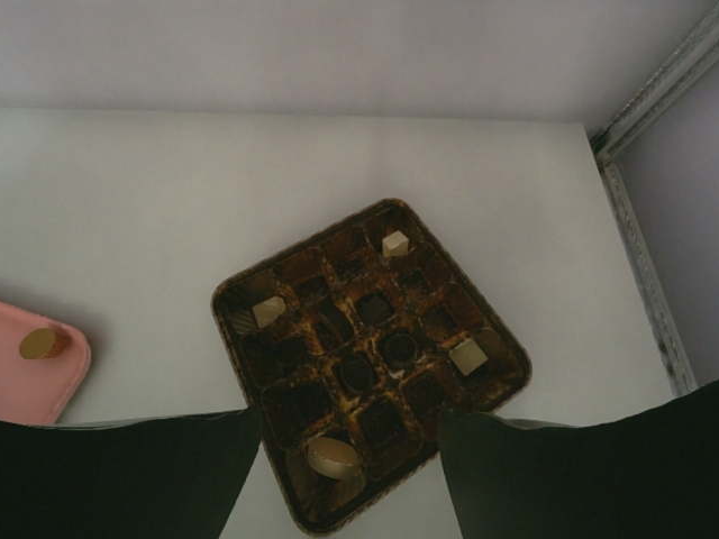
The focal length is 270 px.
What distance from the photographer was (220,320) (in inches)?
8.80

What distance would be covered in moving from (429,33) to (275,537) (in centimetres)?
46.4

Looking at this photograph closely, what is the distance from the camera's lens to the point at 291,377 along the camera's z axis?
209 millimetres

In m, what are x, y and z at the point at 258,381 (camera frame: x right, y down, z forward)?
(-0.073, 0.082, 0.205)

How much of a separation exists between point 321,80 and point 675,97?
395 mm

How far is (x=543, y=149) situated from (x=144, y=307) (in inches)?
19.04

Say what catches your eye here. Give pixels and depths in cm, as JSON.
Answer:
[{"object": "white oval chocolate", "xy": [326, 449], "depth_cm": 20.7}, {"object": "round brown chocolate", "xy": [49, 338], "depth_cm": 25.3}, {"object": "brown box", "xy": [221, 331], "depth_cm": 20.5}]

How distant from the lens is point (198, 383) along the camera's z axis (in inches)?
9.91

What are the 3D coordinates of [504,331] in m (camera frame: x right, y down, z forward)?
(0.110, 0.047, 0.202)

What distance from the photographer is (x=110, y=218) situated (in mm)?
324

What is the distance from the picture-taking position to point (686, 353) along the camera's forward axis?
27.8cm

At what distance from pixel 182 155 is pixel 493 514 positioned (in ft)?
1.429

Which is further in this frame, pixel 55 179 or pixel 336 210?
pixel 55 179

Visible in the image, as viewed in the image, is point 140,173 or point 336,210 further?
point 140,173

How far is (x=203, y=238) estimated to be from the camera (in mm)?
308

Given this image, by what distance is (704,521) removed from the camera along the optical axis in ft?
0.070

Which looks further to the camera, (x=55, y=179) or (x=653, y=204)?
(x=55, y=179)

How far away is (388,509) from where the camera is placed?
0.686ft
